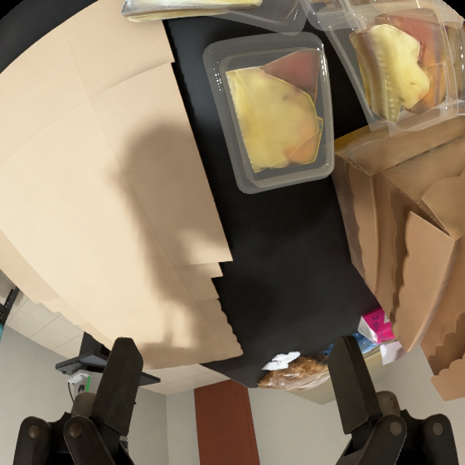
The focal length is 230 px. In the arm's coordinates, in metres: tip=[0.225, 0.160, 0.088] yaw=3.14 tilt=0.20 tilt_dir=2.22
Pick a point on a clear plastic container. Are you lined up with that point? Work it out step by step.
Clear plastic container: pixel (288, 73)
Going straight down, the gripper lands at: (213, 176)
Offset right in the picture ≈ 0.050 m
Offset up in the picture ≈ 0.101 m
Picture right, in the arm's axes = (cos(yaw), sin(yaw)) = (cos(3.14), sin(3.14)) = (-1.000, 0.002)
Picture up, in the arm's axes = (-sin(yaw), cos(yaw)) = (-0.002, -1.000)
Move = offset right · picture right + offset up · picture up = 0.050 · (-1.000, 0.002) + 0.101 · (-0.002, -1.000) = (-0.050, -0.101) m
New position = tip + move = (0.225, 0.160) + (-0.050, -0.101) = (0.175, 0.059) m
Length of the move = √((-0.050)² + (-0.101)²) = 0.113 m
Lined up (within 0.02 m)? 0.113 ≥ 0.02, so no
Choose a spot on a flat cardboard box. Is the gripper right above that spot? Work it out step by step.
Flat cardboard box: pixel (62, 157)
Going straight down, the gripper lands at: (213, 176)
Offset right in the picture ≈ -0.149 m
Offset up in the picture ≈ 0.049 m
Picture right, in the arm's axes = (cos(yaw), sin(yaw)) = (cos(3.14), sin(3.14)) = (-1.000, 0.002)
Picture up, in the arm's axes = (-sin(yaw), cos(yaw)) = (-0.002, -1.000)
Move = offset right · picture right + offset up · picture up = -0.149 · (-1.000, 0.002) + 0.049 · (-0.002, -1.000) = (0.149, -0.049) m
New position = tip + move = (0.225, 0.160) + (0.149, -0.049) = (0.374, 0.111) m
Length of the move = √(0.149² + (-0.049)²) = 0.157 m
Lined up (within 0.02 m)? 0.157 ≥ 0.02, so no
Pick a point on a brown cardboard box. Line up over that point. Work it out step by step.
Brown cardboard box: pixel (356, 155)
Going straight down, the gripper lands at: (213, 176)
Offset right in the picture ≈ 0.113 m
Offset up in the picture ≈ 0.045 m
Picture right, in the arm's axes = (cos(yaw), sin(yaw)) = (cos(3.14), sin(3.14)) = (-1.000, 0.002)
Picture up, in the arm's axes = (-sin(yaw), cos(yaw)) = (-0.002, -1.000)
Move = offset right · picture right + offset up · picture up = 0.113 · (-1.000, 0.002) + 0.045 · (-0.002, -1.000) = (-0.113, -0.045) m
New position = tip + move = (0.225, 0.160) + (-0.113, -0.045) = (0.112, 0.115) m
Length of the move = √((-0.113)² + (-0.045)²) = 0.122 m
Lined up before the move (within 0.02 m)? 0.122 ≥ 0.02, so no
